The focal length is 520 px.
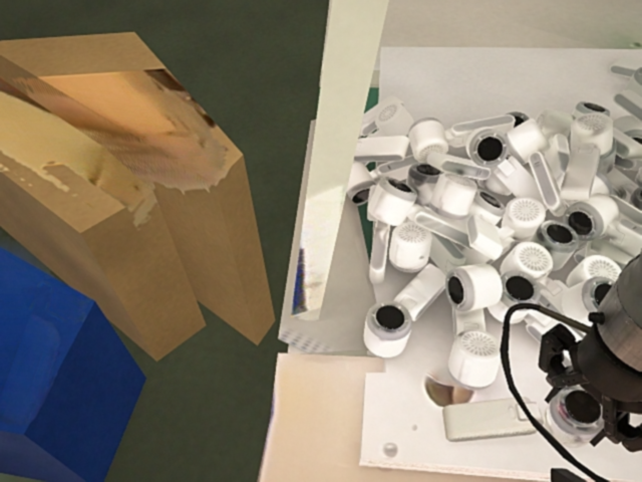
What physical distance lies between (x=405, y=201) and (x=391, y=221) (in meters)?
0.035

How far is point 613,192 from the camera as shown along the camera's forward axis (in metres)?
0.831

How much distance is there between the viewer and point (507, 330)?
0.496 meters

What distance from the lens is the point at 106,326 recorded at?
1267mm

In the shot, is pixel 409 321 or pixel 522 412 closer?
pixel 522 412

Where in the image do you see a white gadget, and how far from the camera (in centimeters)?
(631,107), 89.7 centimeters

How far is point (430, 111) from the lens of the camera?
3.334 ft

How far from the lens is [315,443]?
0.653m

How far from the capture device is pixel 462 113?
1009mm

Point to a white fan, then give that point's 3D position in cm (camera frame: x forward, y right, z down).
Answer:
(485, 425), at (58.3, 18.5, 20.8)

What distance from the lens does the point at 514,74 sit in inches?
42.82

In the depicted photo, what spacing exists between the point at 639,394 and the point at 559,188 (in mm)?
413

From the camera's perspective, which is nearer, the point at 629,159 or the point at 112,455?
the point at 629,159

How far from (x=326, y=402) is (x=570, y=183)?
461mm

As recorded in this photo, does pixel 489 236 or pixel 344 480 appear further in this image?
pixel 489 236

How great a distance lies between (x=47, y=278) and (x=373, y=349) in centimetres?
93.5

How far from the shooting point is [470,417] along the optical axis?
23.40 inches

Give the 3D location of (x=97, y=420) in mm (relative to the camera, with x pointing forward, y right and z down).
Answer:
(1273, -551, 442)

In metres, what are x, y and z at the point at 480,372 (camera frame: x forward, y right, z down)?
(0.613, 0.190, 0.155)
